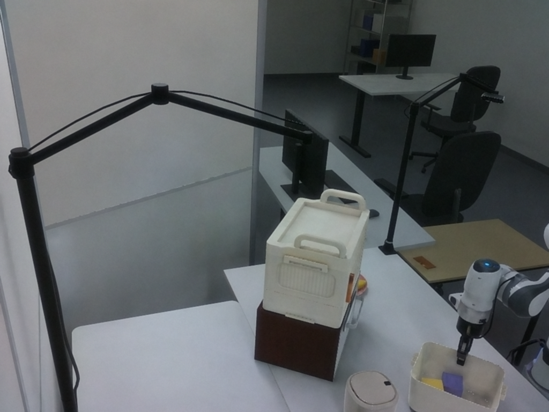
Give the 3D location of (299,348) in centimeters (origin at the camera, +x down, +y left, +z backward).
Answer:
(45.1, -8.0, -162.8)

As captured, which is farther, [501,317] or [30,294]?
[501,317]

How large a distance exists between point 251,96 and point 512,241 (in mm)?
1542

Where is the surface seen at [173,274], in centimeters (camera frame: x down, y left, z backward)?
(30.6, 45.0, -231.1)

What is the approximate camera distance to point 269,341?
165.6 centimetres

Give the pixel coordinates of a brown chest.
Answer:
(289, 333)

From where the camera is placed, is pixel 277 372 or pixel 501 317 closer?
pixel 277 372

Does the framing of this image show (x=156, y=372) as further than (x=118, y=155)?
No

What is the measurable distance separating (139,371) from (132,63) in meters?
1.037

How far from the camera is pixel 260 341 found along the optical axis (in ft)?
5.475

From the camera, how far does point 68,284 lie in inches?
76.90

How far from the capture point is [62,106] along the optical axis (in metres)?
1.690

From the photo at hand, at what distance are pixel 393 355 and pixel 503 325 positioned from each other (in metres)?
1.721

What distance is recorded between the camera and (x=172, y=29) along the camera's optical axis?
1.859 metres

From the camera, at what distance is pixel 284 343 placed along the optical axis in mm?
1638

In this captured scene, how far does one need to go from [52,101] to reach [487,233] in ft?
7.153

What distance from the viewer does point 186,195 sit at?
219.1cm

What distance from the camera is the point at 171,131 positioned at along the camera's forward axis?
202.1cm
